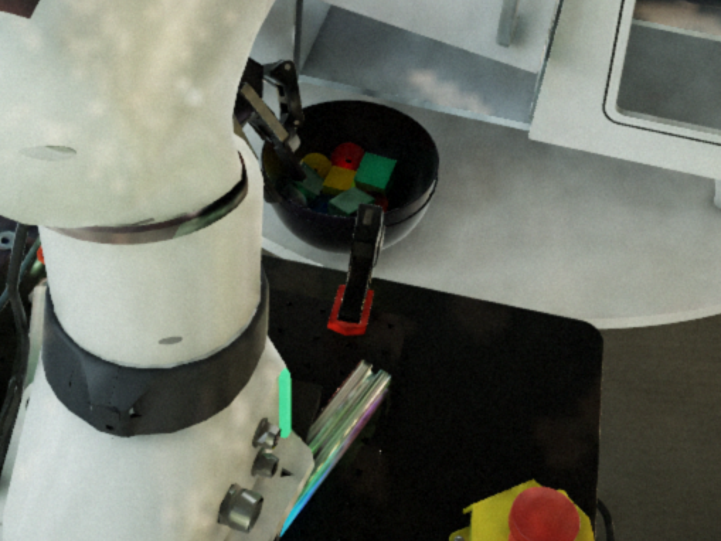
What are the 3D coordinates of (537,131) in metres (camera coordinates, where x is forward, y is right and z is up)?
(1.079, 0.174, 0.138)

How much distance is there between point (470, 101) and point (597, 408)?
0.43m

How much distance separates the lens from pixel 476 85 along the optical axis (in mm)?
1123

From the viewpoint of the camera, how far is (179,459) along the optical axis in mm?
561

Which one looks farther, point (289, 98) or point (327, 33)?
point (327, 33)

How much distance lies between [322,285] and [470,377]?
13.4 cm

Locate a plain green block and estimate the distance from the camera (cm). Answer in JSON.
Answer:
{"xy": [377, 172], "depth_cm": 106.7}

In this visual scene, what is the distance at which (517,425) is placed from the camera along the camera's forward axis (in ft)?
2.50

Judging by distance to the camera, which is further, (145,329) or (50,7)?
(145,329)

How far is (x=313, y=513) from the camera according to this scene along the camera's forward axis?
68.5 centimetres

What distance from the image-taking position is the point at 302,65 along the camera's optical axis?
44.08 inches

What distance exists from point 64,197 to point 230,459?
10.14 inches

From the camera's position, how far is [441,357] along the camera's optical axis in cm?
79.6

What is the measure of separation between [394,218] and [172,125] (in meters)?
0.63

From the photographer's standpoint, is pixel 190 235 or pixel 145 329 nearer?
pixel 190 235

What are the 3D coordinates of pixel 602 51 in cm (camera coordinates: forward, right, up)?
(99.7, 22.0, 19.9)

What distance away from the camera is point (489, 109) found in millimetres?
1099

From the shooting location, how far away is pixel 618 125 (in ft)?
3.45

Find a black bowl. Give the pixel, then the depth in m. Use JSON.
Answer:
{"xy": [335, 244], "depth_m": 1.001}
